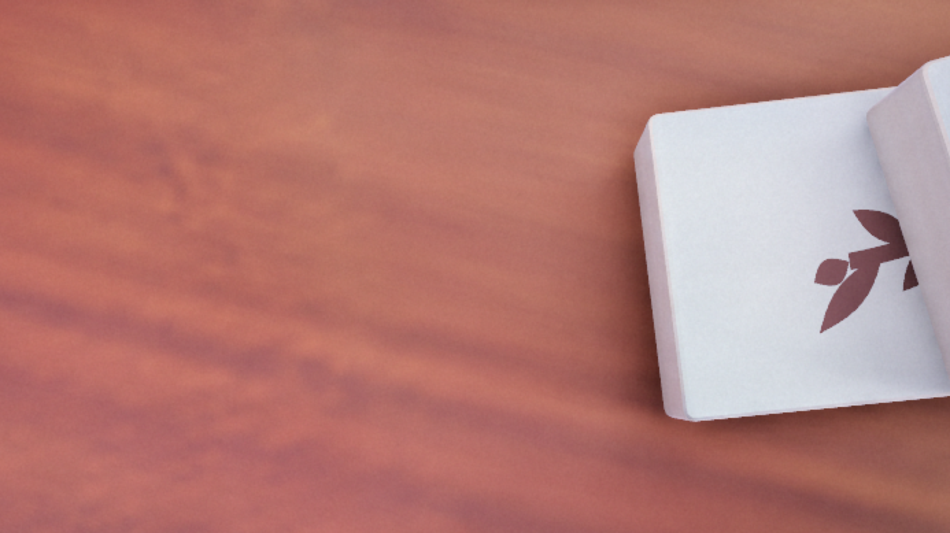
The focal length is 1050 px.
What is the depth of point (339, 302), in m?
0.12
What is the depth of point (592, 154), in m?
0.12
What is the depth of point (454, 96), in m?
0.12
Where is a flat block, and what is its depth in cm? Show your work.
Pixel: (765, 185)
Edge pixels: (773, 101), (809, 409)
Apparent size = √((809 - 773)² + (409 - 101)²) = 310 px
Actual size ≈ 3.0 cm
Distance = focal length × actual size / apparent size = 1050 × 3.0 / 310 = 10.2 cm
